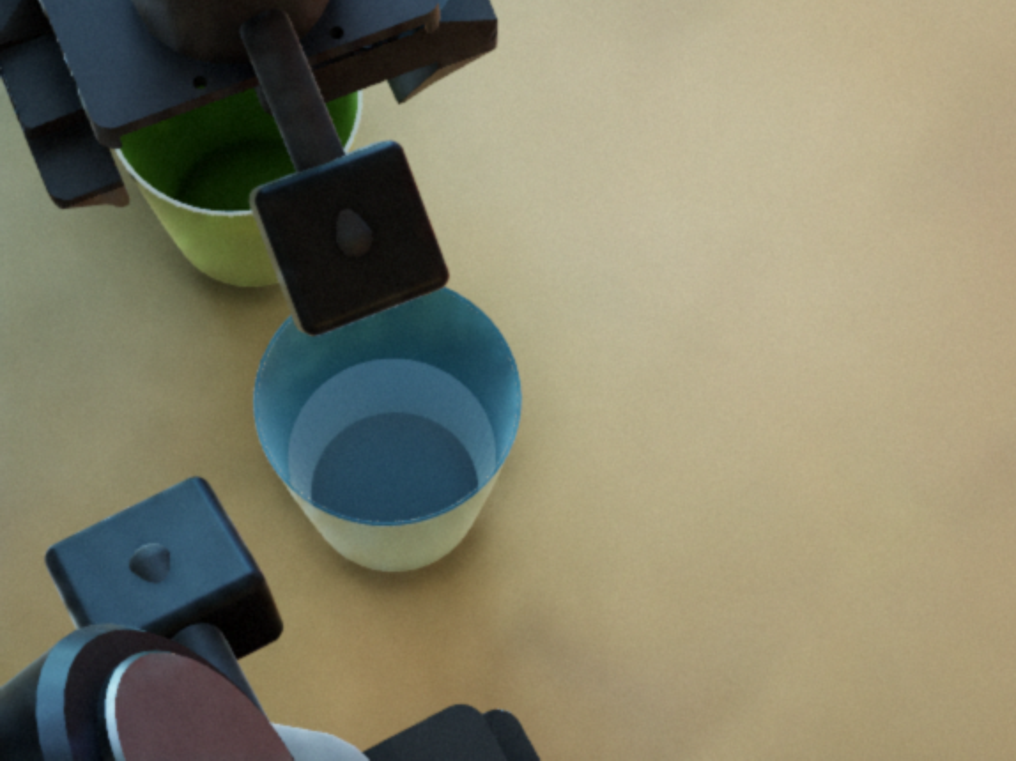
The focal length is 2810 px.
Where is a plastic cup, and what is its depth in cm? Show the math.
Pixel: (407, 476)
Opposite edges: (267, 458), (521, 411)
Apparent size = √((521 - 267)² + (458 - 411)²) = 258 px
Physical size ≈ 7.8 cm
Depth = focal length × physical size / apparent size = 2810 × 7.8 / 258 = 85.0 cm
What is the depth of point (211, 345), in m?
0.91
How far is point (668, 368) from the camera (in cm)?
91.5
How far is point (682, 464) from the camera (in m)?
0.90
